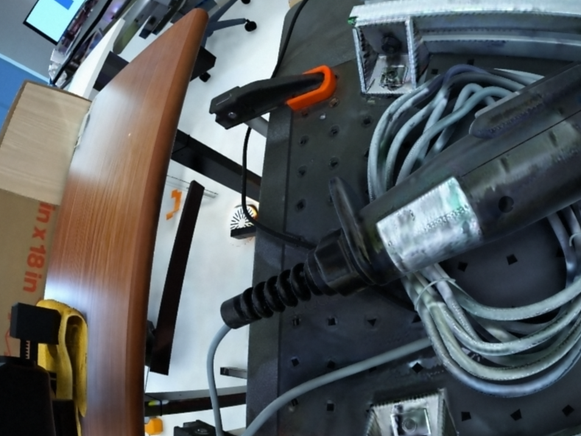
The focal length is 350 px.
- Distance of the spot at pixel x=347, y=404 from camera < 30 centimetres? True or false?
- True.
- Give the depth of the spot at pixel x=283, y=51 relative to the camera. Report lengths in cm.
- 30.1 centimetres from the camera.
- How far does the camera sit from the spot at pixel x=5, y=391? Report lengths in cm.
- Estimated at 14.1 centimetres.
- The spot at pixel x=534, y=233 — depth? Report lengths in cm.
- Roughly 13.8 centimetres.
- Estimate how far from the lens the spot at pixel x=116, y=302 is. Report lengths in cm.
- Its depth is about 29.5 centimetres.
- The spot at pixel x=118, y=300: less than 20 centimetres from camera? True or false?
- False.
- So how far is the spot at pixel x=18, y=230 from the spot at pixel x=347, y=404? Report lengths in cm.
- Straight line: 59.8 centimetres.
